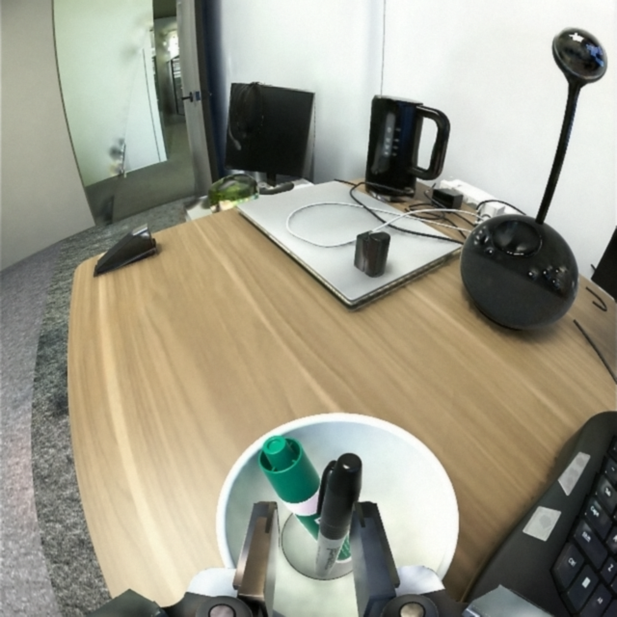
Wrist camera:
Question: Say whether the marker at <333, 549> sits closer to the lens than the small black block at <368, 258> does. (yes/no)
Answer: Yes.

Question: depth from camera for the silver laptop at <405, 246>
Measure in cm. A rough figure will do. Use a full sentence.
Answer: In camera coordinates, the silver laptop at <405, 246> has a depth of 39 centimeters.

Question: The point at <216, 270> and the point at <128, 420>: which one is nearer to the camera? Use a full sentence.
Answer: Between the point at <216, 270> and the point at <128, 420>, the one closer to the camera is the point at <128, 420>.

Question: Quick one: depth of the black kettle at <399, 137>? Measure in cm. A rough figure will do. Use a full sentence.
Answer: The black kettle at <399, 137> sits 46 centimeters from the camera.

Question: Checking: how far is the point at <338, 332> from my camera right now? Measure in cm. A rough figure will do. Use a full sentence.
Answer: From the lens, the point at <338, 332> is about 30 centimeters away.

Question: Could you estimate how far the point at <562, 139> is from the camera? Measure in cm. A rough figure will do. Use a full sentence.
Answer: Judging by eye, the point at <562, 139> is 19 centimeters from the camera.

